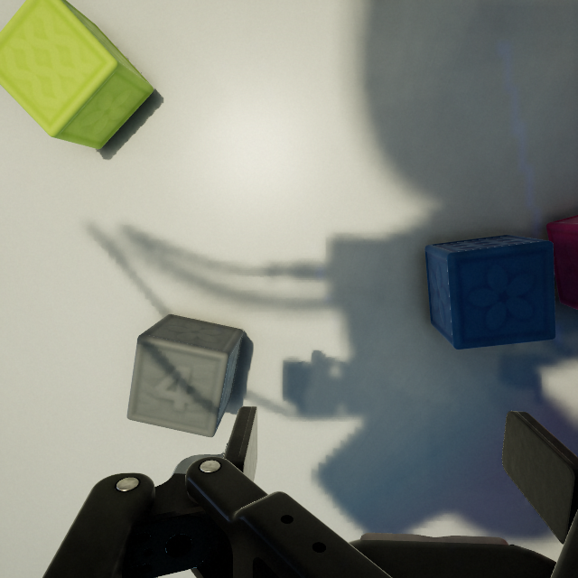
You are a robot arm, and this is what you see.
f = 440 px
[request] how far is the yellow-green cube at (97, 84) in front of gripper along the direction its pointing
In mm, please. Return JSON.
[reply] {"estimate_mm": 83}
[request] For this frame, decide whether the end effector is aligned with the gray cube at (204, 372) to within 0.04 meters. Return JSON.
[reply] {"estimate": false}
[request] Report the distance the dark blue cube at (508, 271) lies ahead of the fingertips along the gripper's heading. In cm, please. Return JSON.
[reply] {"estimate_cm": 7.6}
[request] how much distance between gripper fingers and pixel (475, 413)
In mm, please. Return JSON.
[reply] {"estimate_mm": 172}
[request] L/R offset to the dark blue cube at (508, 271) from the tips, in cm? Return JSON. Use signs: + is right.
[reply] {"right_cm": 8.1}
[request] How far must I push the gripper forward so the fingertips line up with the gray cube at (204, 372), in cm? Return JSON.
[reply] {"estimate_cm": 8.2}
